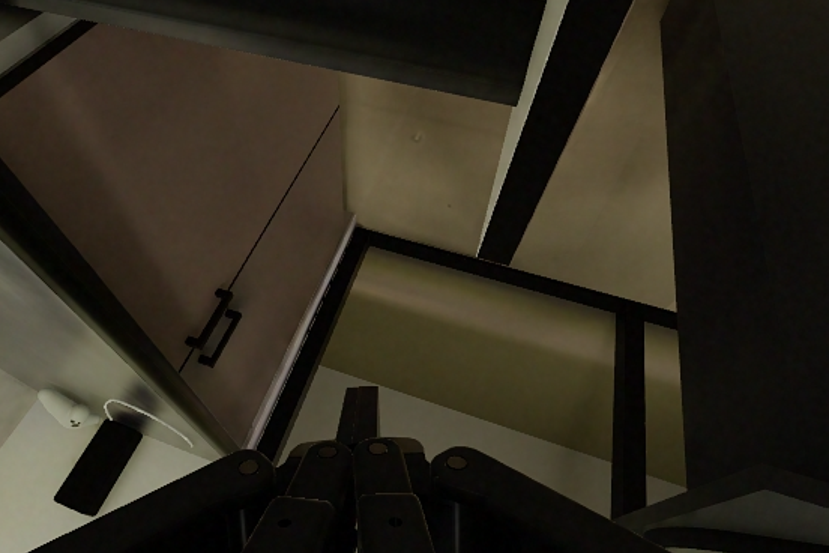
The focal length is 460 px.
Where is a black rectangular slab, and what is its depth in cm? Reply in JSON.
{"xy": [108, 462], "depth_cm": 101.2}
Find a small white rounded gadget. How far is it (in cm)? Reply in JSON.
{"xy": [72, 410], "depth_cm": 100.4}
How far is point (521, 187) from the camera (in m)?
0.207
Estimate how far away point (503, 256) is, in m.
0.247
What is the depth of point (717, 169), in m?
0.454
